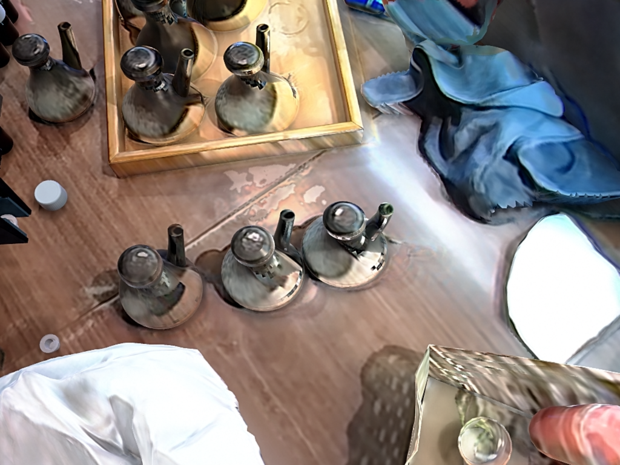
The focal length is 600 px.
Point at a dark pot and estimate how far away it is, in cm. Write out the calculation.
Position in the image: (158, 273)
Edge pixels: (119, 295), (196, 267)
Span in the image = √((196 − 119)² + (295 − 267)²) = 82 px
Physical span ≈ 7.2 cm
Depth = focal length × physical span ÷ span in the image = 600 × 7.2 ÷ 82 = 52.7 cm
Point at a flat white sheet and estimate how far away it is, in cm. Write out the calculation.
Position in the image: (541, 280)
Edge pixels: (517, 247), (599, 338)
Span in the image = √((599 − 517)² + (338 − 247)²) = 122 px
Physical span ≈ 10.9 cm
Depth = focal length × physical span ÷ span in the image = 600 × 10.9 ÷ 122 = 53.6 cm
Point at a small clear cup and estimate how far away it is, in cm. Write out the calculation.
Position in the image: (476, 444)
Edge pixels: (458, 440), (511, 440)
Span in the image = 511 − 458 = 53 px
Physical span ≈ 4.3 cm
Depth = focal length × physical span ÷ span in the image = 600 × 4.3 ÷ 53 = 48.7 cm
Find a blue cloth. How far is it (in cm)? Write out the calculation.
Position in the image: (520, 159)
Edge pixels: (417, 44), (552, 202)
Span in the image = √((552 − 417)² + (202 − 44)²) = 208 px
Physical span ≈ 20.0 cm
Depth = focal length × physical span ÷ span in the image = 600 × 20.0 ÷ 208 = 57.7 cm
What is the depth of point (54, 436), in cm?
36.7
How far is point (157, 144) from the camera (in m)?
0.616
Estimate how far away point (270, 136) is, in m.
0.591
